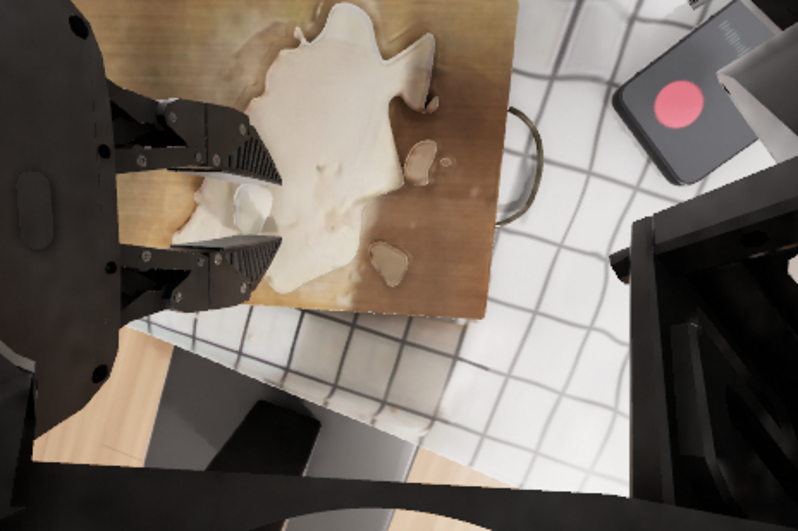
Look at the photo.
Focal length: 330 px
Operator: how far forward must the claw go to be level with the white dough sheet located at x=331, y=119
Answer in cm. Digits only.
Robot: 0.5
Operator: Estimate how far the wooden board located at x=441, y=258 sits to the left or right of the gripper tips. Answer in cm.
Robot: 11.3 right
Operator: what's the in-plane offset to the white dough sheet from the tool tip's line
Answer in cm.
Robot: 4.4 right, then 5.5 up
